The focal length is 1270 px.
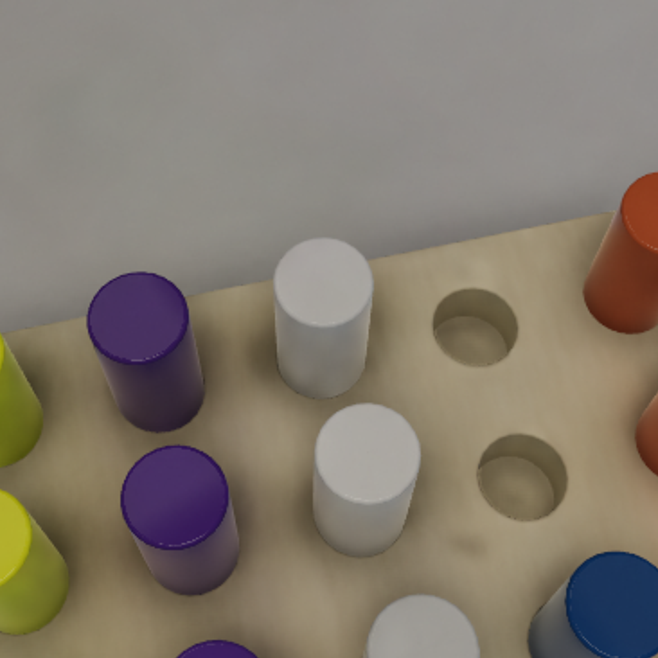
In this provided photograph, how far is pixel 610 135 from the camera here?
0.243 m

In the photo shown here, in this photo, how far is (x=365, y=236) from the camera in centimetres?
23.4

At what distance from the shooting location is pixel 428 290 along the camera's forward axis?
0.695 ft

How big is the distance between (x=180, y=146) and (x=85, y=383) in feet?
0.189

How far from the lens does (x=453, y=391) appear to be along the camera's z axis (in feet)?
0.672

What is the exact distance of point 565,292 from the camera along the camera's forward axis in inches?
8.35

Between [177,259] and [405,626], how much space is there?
9.4 cm

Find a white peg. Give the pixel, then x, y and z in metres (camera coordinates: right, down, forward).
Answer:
[315,356], at (-0.002, 0.004, 0.188)

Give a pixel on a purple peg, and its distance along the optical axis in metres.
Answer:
[177, 502], 0.168 metres

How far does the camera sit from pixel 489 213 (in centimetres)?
23.6

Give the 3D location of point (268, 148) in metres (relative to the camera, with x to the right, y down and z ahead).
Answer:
(-0.011, -0.034, 0.241)

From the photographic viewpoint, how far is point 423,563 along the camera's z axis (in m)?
0.194

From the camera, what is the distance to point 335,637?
0.621 feet

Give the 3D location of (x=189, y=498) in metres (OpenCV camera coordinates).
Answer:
(-0.018, 0.022, 0.168)

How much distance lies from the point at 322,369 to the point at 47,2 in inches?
4.29
